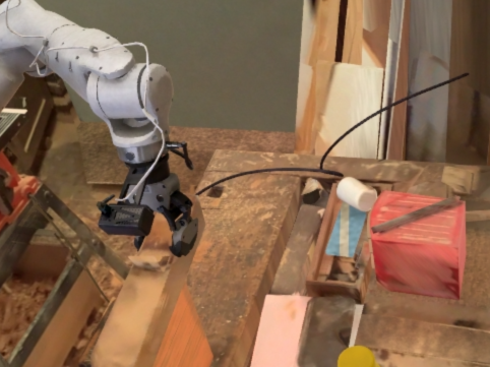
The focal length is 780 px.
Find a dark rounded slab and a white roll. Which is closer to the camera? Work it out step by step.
Dark rounded slab: at (320, 343), depth: about 138.3 cm
White roll: at (359, 195), depth: about 157.3 cm
Comparison: 138.3 < 157.3
Answer: dark rounded slab
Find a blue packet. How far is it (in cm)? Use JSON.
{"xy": [341, 235], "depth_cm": 155.8}
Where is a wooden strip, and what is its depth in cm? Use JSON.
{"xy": [487, 213], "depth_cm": 154.0}
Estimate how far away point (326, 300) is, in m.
1.46
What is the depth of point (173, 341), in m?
1.21
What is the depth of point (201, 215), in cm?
125.1
